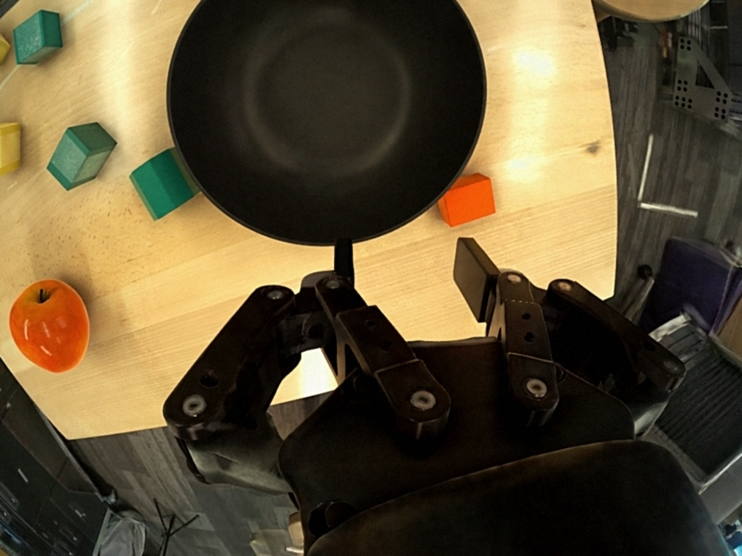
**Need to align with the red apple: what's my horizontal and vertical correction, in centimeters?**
25.7 left, then 7.8 down

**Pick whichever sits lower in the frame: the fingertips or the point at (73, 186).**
the fingertips

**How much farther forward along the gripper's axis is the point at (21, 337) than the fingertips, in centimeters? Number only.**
2.2

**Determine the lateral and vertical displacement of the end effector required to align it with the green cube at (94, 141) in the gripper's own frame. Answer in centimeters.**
19.9 left, then 6.1 up

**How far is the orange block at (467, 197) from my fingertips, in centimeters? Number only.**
10.8

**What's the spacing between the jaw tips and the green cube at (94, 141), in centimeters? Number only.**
22.3

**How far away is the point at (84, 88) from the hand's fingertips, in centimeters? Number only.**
26.8

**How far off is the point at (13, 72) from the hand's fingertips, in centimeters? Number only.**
35.4

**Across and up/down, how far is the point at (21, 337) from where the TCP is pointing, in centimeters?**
28.9 left, then 6.4 down

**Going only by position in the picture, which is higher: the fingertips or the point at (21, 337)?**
the fingertips

